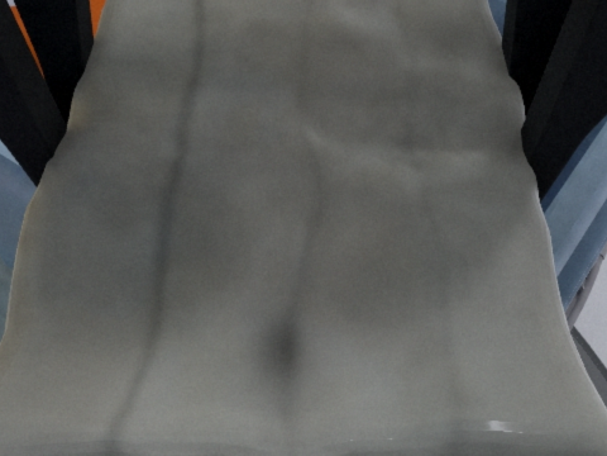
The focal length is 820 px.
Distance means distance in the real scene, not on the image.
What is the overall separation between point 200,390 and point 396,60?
0.084 meters

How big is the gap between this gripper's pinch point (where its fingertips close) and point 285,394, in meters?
0.029

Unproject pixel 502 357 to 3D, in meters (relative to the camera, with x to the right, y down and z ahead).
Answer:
(0.027, 0.018, 0.111)

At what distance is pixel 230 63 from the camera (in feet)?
0.520

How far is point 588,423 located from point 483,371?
0.047ft

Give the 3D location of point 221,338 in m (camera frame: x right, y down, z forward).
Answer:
(-0.011, 0.015, 0.112)

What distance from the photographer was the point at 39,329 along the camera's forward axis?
115 millimetres

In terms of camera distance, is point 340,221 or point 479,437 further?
point 340,221

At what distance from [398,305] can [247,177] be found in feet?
0.118

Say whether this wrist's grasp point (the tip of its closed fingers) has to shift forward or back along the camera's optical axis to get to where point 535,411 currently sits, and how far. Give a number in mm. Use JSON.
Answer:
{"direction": "back", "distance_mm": 29}

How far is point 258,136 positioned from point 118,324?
0.044 metres

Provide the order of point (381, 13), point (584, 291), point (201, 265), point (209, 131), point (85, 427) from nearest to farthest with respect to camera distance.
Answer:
point (85, 427), point (201, 265), point (209, 131), point (381, 13), point (584, 291)

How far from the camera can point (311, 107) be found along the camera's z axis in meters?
0.150

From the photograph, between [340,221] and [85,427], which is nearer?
[85,427]

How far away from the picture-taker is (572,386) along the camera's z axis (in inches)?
4.26

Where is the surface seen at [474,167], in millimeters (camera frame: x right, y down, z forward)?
(29, -10, 140)

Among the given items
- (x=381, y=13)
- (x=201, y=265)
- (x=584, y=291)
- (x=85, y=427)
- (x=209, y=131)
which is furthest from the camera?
(x=584, y=291)

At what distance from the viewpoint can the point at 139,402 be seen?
10.4 cm

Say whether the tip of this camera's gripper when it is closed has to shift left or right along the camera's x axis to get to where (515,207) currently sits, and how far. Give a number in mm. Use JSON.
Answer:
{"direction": "right", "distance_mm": 36}

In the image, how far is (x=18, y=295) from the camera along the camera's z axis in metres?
0.120

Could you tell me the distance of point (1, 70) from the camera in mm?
124

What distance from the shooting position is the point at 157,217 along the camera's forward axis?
0.132m

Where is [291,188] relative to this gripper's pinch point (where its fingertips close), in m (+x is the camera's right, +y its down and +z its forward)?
(0.000, -0.037, 0.001)

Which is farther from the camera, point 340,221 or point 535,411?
point 340,221

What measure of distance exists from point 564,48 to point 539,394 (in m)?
0.055

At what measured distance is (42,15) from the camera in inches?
6.19

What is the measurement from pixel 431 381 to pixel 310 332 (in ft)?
0.059
